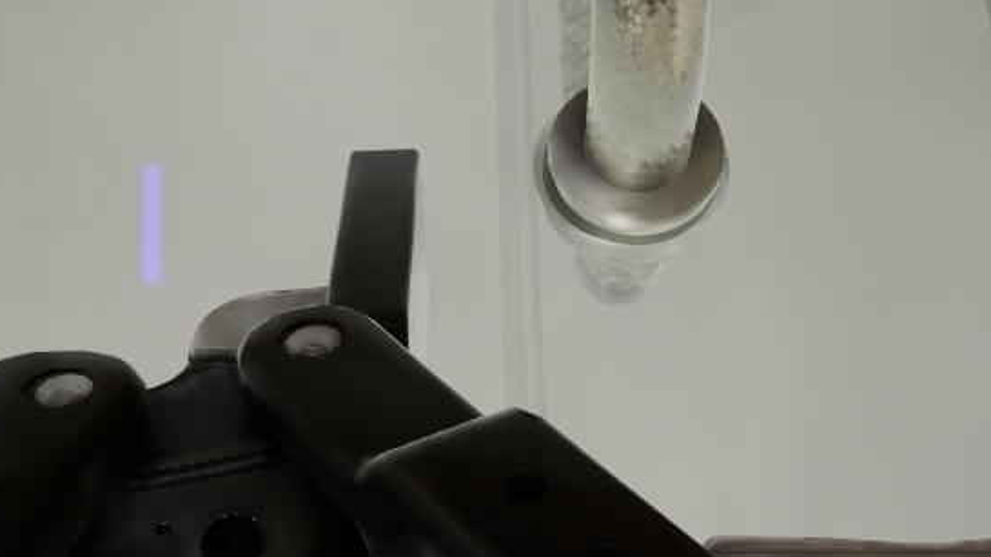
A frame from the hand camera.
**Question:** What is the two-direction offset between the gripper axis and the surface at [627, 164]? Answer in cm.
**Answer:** left 0.5cm; down 3.6cm

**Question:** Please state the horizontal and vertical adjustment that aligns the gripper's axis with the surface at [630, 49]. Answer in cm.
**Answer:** left 0.7cm; down 1.2cm

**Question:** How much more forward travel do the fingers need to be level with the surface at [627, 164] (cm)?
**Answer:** ~8.6cm

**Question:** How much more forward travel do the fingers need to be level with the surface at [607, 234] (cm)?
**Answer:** ~9.1cm

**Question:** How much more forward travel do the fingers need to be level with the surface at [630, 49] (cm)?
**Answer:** ~7.6cm

